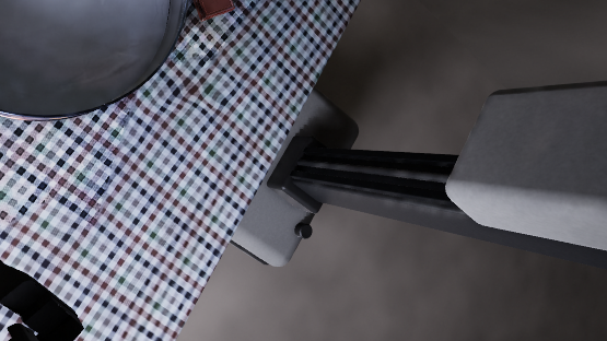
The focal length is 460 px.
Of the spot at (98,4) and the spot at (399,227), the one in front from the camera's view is the spot at (98,4).
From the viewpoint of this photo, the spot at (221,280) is 4.4 feet away.
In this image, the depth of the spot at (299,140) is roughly 3.9 feet.
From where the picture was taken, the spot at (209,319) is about 4.4 feet away.
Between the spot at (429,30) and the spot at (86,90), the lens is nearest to the spot at (86,90).
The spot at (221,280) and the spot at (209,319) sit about 0.4 feet from each other.
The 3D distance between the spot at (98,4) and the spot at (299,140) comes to 2.6 feet.
